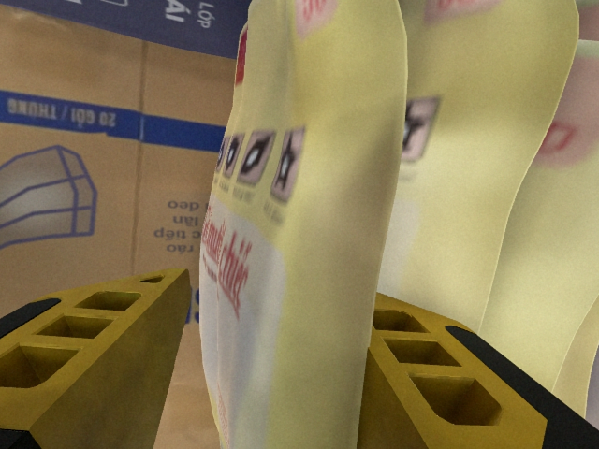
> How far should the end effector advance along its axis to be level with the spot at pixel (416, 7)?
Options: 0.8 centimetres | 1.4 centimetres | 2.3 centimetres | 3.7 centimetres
3.7 centimetres
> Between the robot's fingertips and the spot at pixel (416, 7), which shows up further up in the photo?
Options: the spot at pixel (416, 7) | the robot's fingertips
the spot at pixel (416, 7)
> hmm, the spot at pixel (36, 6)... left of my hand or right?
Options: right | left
left
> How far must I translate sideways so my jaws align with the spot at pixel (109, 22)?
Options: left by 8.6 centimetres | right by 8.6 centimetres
left by 8.6 centimetres
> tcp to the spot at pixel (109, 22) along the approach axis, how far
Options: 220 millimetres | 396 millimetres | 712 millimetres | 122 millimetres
122 millimetres
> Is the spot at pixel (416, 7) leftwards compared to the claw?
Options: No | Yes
No
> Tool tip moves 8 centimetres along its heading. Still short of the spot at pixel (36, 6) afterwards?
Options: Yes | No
Yes
